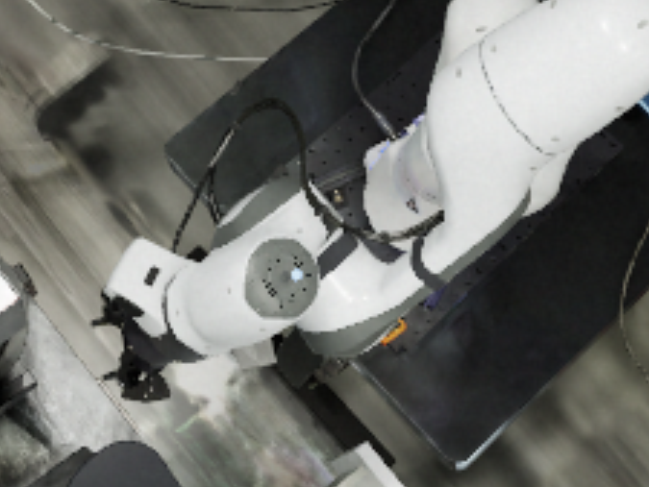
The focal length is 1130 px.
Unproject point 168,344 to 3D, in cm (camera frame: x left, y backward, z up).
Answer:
(14.4, -103.3, -9.4)

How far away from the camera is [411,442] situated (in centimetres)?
226.9

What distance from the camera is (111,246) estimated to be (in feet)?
7.434

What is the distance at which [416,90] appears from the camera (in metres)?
1.629

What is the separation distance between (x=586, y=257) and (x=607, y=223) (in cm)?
6.1

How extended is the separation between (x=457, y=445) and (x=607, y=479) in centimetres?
92.7

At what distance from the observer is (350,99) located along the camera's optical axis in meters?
1.616

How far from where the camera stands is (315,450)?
2.227 m

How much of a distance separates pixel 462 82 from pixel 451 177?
7.8cm

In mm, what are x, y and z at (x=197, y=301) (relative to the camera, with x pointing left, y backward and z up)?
(110, -971, -50)

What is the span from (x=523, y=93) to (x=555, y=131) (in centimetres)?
3.8

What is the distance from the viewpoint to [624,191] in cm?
166.2

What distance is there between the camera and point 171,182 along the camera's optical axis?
2330mm

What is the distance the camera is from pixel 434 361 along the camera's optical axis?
1535 millimetres

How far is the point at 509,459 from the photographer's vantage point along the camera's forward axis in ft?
7.541

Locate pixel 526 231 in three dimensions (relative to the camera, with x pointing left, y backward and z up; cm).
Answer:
(-27.4, -159.9, 1.4)
